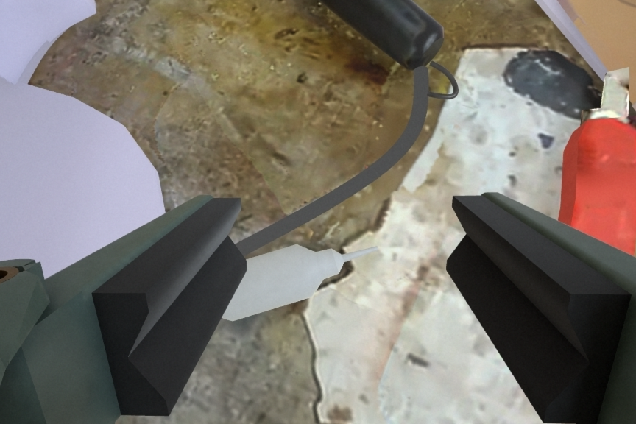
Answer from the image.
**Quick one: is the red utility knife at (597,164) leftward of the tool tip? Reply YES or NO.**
NO

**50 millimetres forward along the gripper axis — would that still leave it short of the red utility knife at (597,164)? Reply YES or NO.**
YES

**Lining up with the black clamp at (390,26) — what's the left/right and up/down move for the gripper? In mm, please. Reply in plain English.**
In the plane at right angles to the fingers, the tool must move to align with the black clamp at (390,26) by 25 millimetres right and 73 millimetres up.

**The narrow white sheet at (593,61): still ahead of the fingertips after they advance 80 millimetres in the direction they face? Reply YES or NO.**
YES

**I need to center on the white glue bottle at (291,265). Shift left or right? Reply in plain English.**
The white glue bottle at (291,265) is positioned to the gripper's left.

